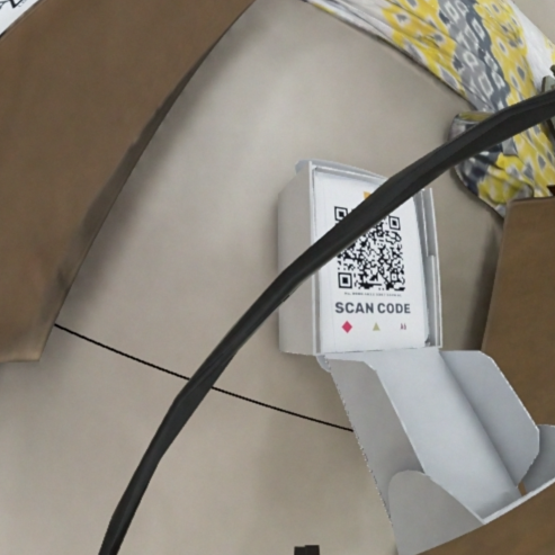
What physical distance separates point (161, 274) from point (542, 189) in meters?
0.608

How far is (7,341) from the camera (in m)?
0.182

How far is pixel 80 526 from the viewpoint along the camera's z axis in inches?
9.15

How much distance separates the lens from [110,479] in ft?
0.825

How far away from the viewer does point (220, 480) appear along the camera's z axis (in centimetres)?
28.1

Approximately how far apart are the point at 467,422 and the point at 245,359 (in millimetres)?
189

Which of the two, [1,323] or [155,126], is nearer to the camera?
[1,323]

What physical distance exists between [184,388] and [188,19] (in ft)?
0.909

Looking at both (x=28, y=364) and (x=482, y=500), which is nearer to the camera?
(x=482, y=500)

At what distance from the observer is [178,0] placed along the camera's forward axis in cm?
20.9

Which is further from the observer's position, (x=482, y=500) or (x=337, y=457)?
(x=337, y=457)

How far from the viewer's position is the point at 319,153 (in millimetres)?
361

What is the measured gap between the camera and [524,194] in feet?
1.415

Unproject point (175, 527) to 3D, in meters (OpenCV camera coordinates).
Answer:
(-0.096, 0.219, 0.260)

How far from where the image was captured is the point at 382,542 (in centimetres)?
32.0

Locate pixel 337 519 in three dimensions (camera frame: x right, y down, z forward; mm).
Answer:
(58, 247, 308)

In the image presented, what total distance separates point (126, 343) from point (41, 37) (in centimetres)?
23.0

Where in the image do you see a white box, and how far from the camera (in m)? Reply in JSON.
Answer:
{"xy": [459, 438], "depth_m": 0.210}
